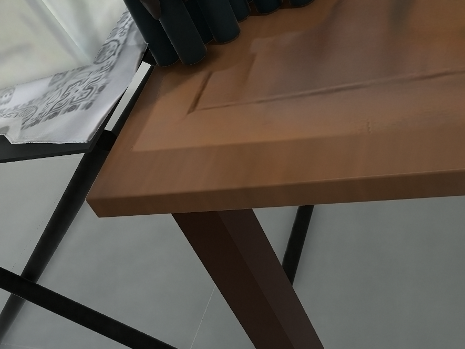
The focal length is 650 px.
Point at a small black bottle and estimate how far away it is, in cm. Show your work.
Location: (184, 30)
Edges: (161, 23), (187, 10)
Size in pixels = √((187 - 161)² + (23 - 10)²) = 29 px
Physical size ≈ 1.8 cm
Depth = focal length × physical size / size in pixels = 650 × 1.8 / 29 = 40.3 cm
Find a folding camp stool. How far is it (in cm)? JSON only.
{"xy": [66, 120], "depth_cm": 39.4}
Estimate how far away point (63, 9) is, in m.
0.44
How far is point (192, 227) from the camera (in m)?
0.42
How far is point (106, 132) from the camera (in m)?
0.45
